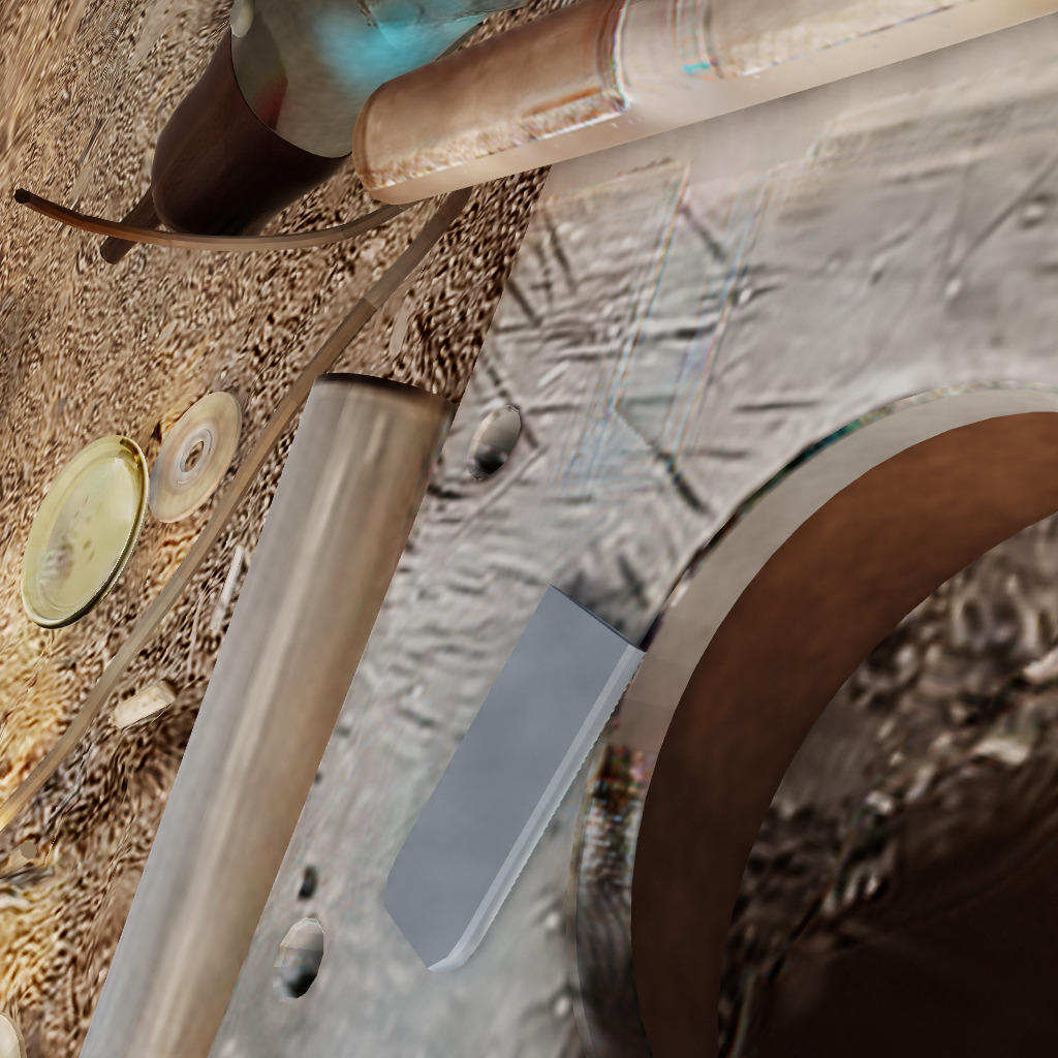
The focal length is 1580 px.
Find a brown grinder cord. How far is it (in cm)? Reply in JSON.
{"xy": [369, 302], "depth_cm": 47.9}
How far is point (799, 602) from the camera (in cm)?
28.2
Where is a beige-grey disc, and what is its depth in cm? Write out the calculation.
Position in the image: (224, 433)
Edges: (163, 521), (227, 392)
Size in pixels = sqrt((227 - 163)^2 + (521 - 392)^2) = 144 px
Physical size: about 5.9 cm
Distance from the camera = focal length * physical size / size in pixels = 1580 * 5.9 / 144 = 64.7 cm
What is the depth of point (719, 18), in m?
0.266
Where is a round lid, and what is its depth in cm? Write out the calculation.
Position in the image: (115, 480)
Edges: (42, 628), (128, 438)
Size in pixels = sqrt((128 - 42)^2 + (628 - 438)^2) = 209 px
Physical size: about 8.8 cm
Distance from the camera = focal length * physical size / size in pixels = 1580 * 8.8 / 209 = 66.5 cm
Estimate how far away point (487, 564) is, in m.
0.302
